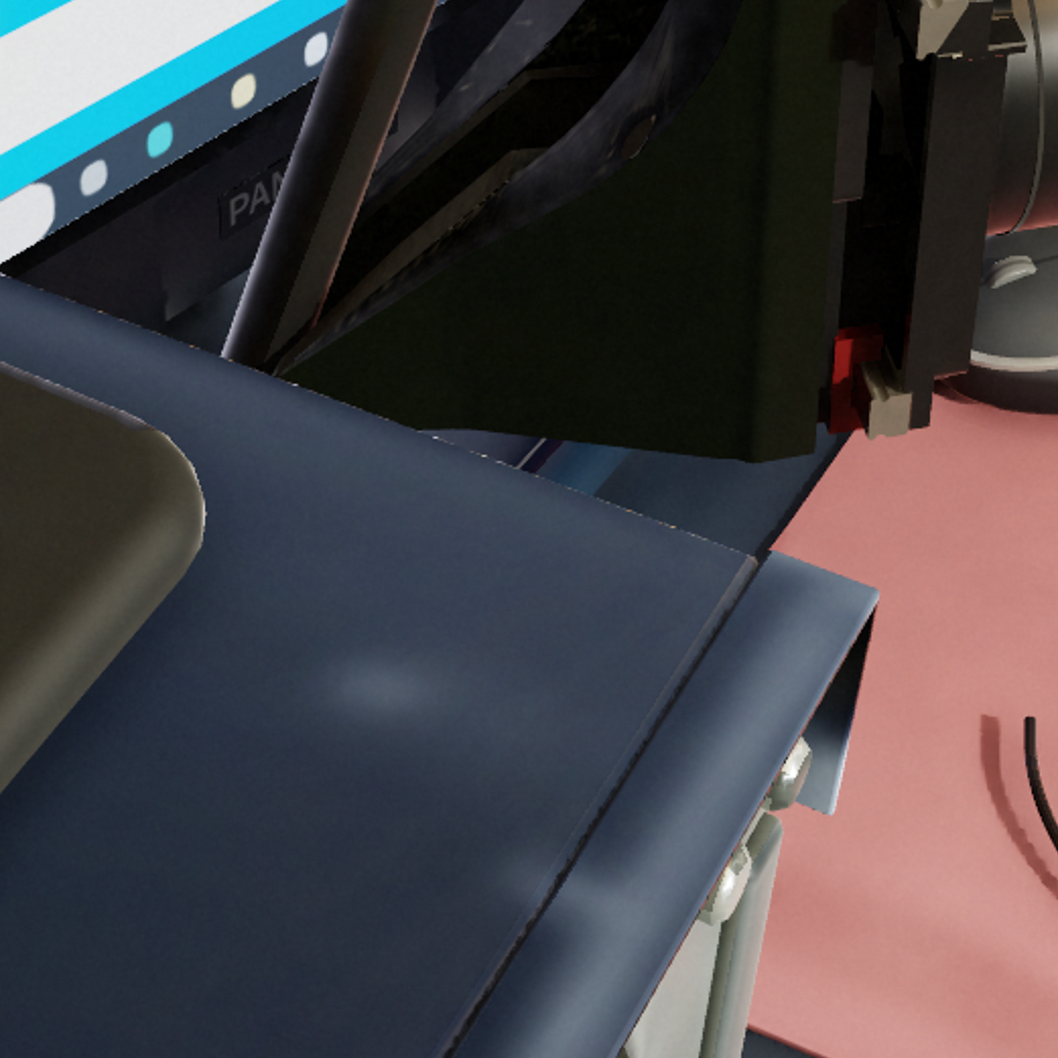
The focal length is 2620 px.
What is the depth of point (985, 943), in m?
0.501
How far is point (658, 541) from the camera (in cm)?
21.3
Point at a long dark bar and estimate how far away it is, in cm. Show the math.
Pixel: (309, 210)
Edge pixels: (339, 22), (418, 52)
Apparent span = sqrt((418 - 339)^2 + (52 - 22)^2) = 85 px
True span: about 1.2 cm
Distance = focal length * true span / apparent span = 2620 * 1.2 / 85 = 37.0 cm
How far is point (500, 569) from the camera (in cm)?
20.8
